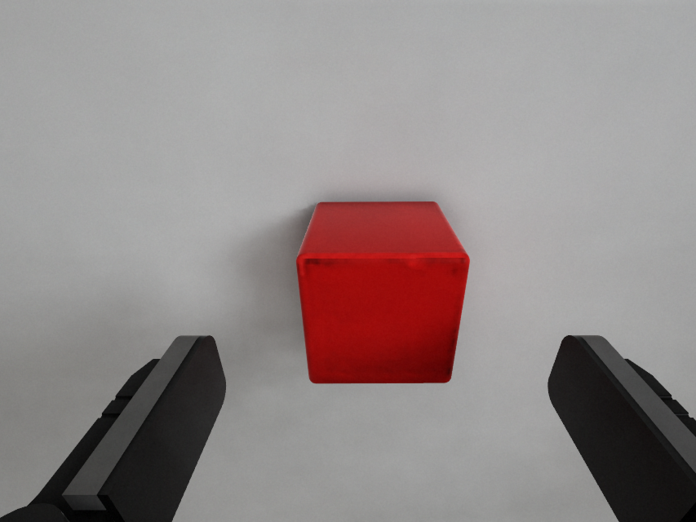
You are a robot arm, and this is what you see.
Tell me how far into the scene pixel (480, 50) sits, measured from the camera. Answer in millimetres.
105 millimetres
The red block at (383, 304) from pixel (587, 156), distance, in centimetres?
9.4 centimetres
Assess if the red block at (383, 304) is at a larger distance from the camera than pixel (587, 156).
No
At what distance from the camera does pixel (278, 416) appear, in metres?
0.191 metres
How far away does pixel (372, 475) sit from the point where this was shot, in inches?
8.5 inches
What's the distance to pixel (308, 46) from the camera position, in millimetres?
108 millimetres
